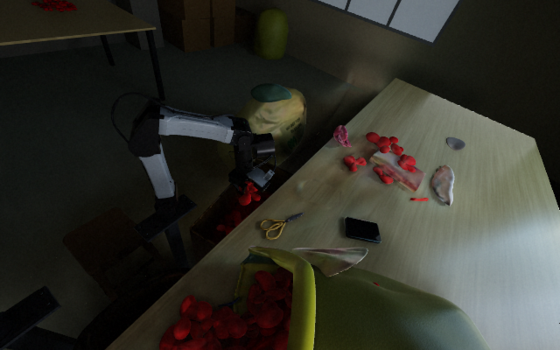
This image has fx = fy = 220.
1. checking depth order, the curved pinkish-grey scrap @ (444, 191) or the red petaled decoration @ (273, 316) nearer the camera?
From the camera's viewpoint, the closer of the curved pinkish-grey scrap @ (444, 191) and the red petaled decoration @ (273, 316) is the red petaled decoration.
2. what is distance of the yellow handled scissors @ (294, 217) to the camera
The camera is separated from the yellow handled scissors @ (294, 217) by 959 millimetres.
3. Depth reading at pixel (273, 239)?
Along the camera's viewing axis, pixel (273, 239) is 874 millimetres out.
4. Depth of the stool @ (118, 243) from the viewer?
The distance between the lens and the stool @ (118, 243) is 1061 millimetres.
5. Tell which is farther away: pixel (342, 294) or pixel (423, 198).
Depth comparison of pixel (342, 294) and pixel (423, 198): the farther is pixel (423, 198).
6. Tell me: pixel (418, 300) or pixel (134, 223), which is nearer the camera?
For pixel (418, 300) versus pixel (134, 223), closer to the camera is pixel (418, 300).
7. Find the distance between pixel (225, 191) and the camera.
As far as I can tell, pixel (225, 191) is 1324 millimetres from the camera.
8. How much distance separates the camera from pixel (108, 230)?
Pixel (108, 230) is at a depth of 1092 millimetres.
